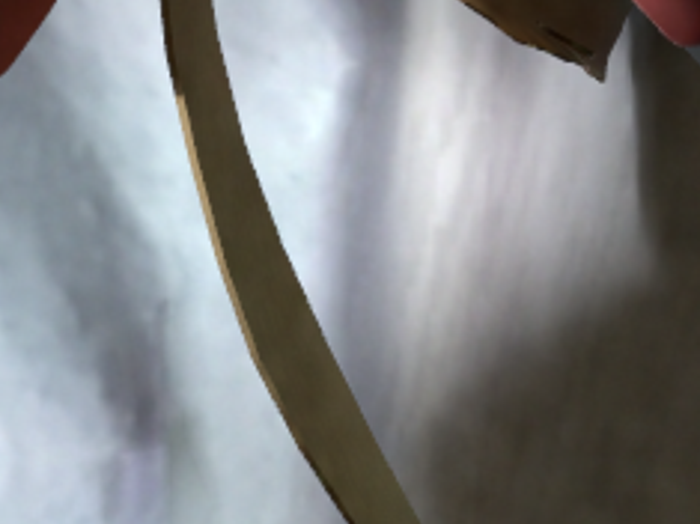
estimated depth of the curved brown cardboard sheet at (317, 397):
16 centimeters
depth order pixel (37, 296) vs pixel (689, 28) - farther:
Pixel (37, 296)
farther from lens, pixel (284, 355) or pixel (58, 433):
Pixel (58, 433)
pixel (284, 355) to pixel (58, 433) dist:
6 centimeters
